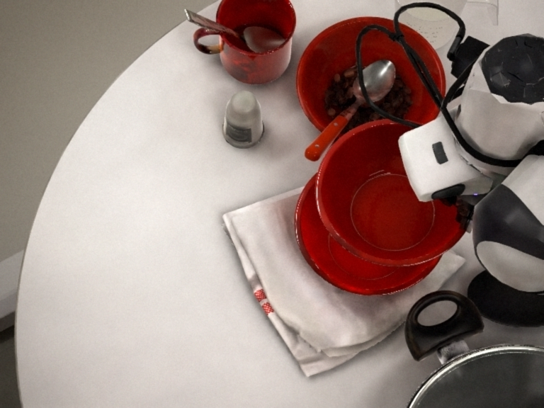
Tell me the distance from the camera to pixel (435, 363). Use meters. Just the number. 2.10
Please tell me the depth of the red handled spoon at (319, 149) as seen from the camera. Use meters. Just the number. 2.10
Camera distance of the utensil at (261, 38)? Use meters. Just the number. 2.23
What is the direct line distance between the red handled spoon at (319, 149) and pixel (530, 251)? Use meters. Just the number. 0.49
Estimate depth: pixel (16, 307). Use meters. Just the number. 2.12
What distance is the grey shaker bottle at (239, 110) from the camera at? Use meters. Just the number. 2.14
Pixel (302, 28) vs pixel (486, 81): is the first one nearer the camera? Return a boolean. False
